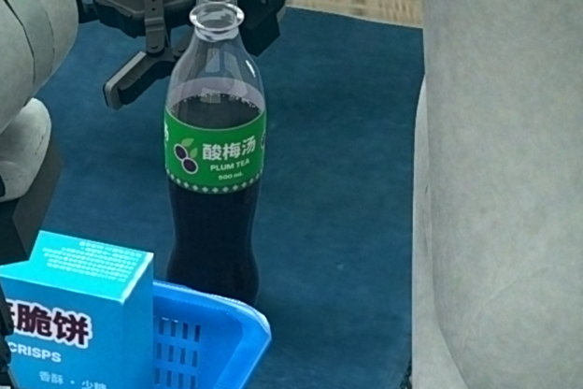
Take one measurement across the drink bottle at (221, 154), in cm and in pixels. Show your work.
Actual size ≈ 6.2 cm
Opposite edges: (165, 154), (264, 154)
Size in the image = 264 − 165 = 99 px
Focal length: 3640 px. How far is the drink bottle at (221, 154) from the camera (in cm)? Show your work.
Distance from the camera = focal length × actual size ÷ size in the image = 3640 × 6.2 ÷ 99 = 228.0 cm
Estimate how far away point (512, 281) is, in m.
1.449
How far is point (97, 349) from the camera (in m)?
2.115
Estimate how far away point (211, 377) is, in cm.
220.1
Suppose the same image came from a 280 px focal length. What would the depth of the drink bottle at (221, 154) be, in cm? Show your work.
Distance from the camera = focal length × actual size ÷ size in the image = 280 × 6.2 ÷ 99 = 17.5 cm
